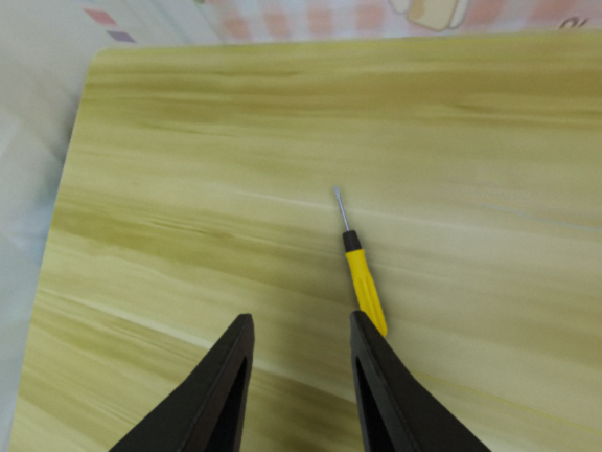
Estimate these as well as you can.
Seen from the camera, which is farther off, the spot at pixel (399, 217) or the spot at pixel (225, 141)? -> the spot at pixel (225, 141)
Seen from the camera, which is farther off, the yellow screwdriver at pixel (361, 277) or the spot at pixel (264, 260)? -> the spot at pixel (264, 260)
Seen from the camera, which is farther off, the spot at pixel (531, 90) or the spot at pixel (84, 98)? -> the spot at pixel (84, 98)
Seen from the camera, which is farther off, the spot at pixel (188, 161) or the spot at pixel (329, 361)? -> the spot at pixel (188, 161)
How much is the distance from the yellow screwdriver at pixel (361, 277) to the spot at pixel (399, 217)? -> 2.6 inches
